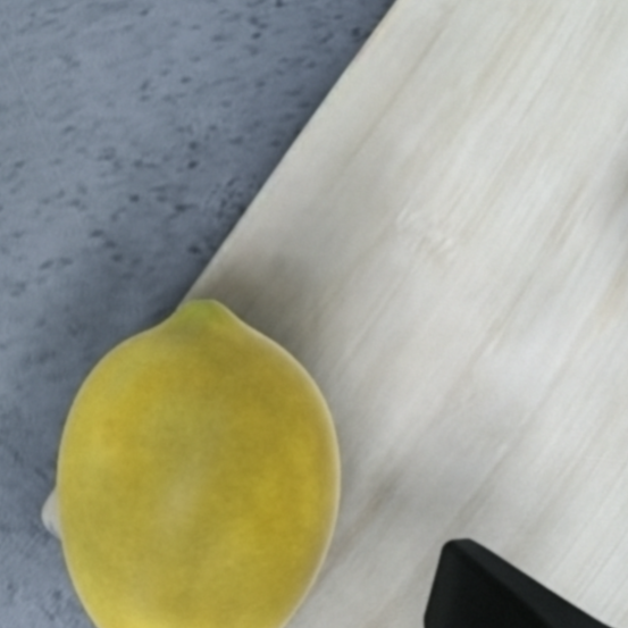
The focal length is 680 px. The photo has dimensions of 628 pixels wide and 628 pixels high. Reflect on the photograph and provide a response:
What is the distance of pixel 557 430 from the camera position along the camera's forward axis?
17.5 cm

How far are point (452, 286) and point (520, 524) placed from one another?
0.066 metres

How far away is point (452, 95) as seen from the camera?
0.193 m

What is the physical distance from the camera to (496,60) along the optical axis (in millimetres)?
193

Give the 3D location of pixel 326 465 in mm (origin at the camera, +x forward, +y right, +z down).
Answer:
(137, 3, 31)

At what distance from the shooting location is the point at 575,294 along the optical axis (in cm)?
18.0

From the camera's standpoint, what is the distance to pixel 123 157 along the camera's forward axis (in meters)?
0.222

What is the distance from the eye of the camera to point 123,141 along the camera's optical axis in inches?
8.76

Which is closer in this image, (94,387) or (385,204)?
(94,387)

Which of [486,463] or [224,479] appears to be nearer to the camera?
[224,479]

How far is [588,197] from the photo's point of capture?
0.184m

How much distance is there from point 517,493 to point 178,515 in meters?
0.098

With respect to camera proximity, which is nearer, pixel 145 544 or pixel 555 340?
pixel 145 544

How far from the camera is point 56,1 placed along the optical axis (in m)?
0.237

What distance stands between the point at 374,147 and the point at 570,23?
0.078 metres

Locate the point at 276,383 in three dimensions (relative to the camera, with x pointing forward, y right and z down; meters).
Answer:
(0.133, -0.007, 0.014)

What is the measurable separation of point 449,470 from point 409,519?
17 mm

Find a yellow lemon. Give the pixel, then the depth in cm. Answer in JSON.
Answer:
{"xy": [246, 470], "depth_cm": 12.2}
